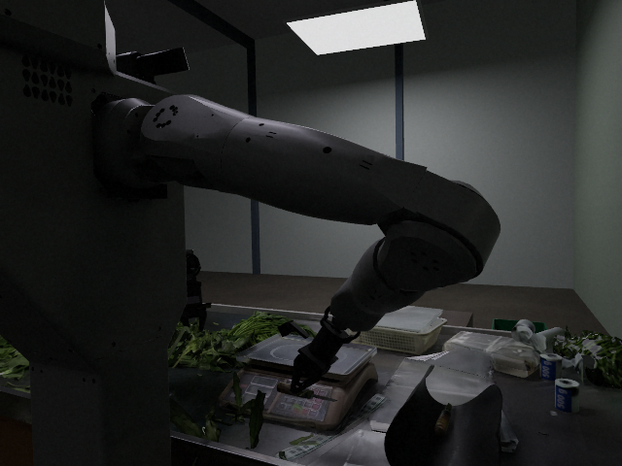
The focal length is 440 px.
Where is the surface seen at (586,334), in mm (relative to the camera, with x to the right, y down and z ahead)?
(858, 316, 1364)

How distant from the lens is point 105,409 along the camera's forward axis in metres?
0.709

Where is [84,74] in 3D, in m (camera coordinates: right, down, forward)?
(-0.347, -0.243, 0.669)

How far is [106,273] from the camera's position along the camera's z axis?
0.708 m

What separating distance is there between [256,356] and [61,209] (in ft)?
2.415

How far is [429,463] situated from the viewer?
86.9cm

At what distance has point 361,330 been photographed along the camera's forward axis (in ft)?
2.665

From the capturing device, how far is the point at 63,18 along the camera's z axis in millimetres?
593

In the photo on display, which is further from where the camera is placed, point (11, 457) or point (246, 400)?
point (11, 457)

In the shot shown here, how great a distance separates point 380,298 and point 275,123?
285 millimetres

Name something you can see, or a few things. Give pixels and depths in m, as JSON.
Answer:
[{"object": "white blue cylinder", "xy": [548, 365], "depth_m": 1.298}, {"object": "label strip", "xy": [291, 453], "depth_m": 0.925}]

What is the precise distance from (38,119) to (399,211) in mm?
507

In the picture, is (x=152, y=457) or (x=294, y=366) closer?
(x=152, y=457)

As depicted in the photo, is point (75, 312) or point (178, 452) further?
point (178, 452)

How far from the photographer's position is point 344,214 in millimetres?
513

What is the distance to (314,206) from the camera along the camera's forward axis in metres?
0.527

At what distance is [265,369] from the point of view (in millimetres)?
1208

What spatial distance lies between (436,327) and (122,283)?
3.781 ft
